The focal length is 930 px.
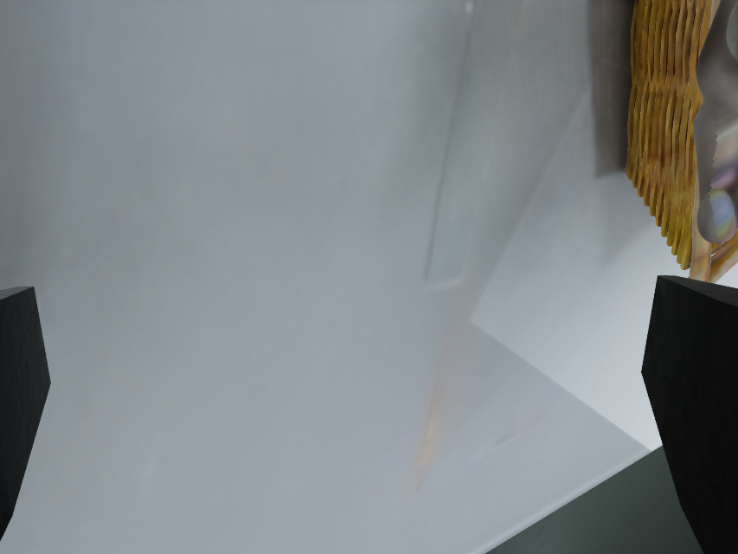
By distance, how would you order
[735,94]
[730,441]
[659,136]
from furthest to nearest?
[659,136] → [735,94] → [730,441]

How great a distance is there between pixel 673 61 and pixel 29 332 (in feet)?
1.15

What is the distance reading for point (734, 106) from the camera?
21.9 centimetres

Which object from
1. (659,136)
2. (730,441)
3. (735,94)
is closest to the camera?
(730,441)

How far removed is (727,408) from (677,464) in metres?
0.01

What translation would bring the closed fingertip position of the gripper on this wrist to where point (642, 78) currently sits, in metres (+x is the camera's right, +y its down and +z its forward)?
(0.124, -0.092, 0.336)

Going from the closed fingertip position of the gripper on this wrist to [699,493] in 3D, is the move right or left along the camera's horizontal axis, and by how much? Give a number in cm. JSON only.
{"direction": "right", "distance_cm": 2.7}

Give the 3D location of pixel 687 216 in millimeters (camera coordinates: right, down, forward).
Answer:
(144, -27, 423)

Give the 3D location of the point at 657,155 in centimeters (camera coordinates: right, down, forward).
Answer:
(13.3, -5.6, 43.3)

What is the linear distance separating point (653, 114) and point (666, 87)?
21 mm

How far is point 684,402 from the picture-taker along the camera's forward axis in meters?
0.07

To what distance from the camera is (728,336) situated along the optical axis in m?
0.07

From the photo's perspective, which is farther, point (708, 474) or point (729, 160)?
point (729, 160)

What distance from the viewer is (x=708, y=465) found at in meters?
0.07

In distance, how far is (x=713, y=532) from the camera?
0.227 feet

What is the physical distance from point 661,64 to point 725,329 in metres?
0.35

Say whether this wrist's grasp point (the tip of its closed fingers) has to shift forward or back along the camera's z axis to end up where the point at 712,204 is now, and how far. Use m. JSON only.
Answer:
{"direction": "forward", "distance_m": 0.135}

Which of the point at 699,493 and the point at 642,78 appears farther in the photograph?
the point at 642,78

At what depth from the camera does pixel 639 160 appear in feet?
1.49

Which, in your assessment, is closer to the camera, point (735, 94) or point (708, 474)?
point (708, 474)

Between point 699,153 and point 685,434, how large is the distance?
0.17 meters

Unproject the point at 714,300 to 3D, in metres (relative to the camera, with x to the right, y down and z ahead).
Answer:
(0.025, 0.002, 0.068)

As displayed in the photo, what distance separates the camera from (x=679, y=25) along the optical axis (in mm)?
361

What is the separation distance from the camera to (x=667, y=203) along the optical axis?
1.440 ft

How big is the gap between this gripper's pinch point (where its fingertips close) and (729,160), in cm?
16.6

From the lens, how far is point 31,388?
0.262ft
